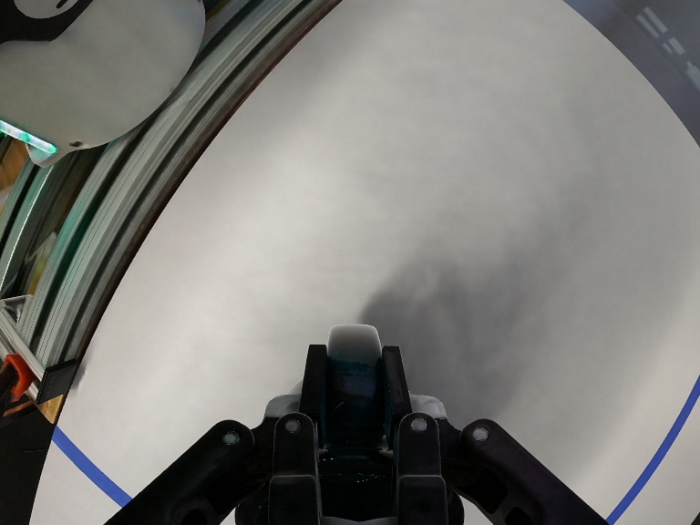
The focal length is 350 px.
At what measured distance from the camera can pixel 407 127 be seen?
223 mm

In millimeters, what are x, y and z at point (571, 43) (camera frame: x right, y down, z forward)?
(199, -197, 228)

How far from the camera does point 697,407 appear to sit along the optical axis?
227mm

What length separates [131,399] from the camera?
21.7cm

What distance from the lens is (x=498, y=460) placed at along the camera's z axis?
8.2 cm

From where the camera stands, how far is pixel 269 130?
0.222 meters

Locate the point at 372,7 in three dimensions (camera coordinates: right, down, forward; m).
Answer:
(0.017, -0.200, 0.224)

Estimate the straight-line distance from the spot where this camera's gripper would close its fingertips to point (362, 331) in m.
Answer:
0.022

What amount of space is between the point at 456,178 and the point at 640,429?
0.297 m

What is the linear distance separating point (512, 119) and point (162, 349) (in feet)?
0.993

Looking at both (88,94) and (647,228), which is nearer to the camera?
(88,94)

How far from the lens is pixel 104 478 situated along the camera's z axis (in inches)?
8.47

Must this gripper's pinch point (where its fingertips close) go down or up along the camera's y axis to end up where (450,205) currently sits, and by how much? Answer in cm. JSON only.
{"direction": "up", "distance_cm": 8.0}

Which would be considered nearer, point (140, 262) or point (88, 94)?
point (88, 94)

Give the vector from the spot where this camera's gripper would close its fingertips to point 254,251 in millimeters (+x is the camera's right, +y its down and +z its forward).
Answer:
(-63, -50, 78)

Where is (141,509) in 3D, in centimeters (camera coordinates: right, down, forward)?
(-5.4, 6.4, 6.3)

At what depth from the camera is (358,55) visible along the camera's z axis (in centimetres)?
22.3

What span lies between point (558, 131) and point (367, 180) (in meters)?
0.158

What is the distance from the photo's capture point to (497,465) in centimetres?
8.1

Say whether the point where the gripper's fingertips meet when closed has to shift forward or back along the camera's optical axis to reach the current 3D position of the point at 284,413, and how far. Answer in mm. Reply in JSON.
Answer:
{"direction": "back", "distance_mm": 36}

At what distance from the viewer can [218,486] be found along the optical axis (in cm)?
9.3

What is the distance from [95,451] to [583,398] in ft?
1.352

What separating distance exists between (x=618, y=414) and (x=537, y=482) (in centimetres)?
25.1

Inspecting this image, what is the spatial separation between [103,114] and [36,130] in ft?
0.156
